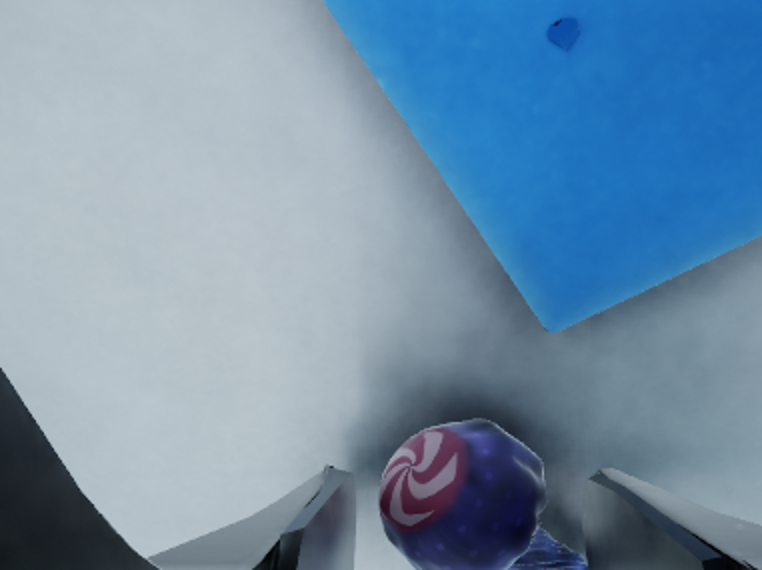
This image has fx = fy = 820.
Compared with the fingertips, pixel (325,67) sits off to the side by twenty millimetres to the left.
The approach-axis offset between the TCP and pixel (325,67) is sixteen millimetres.
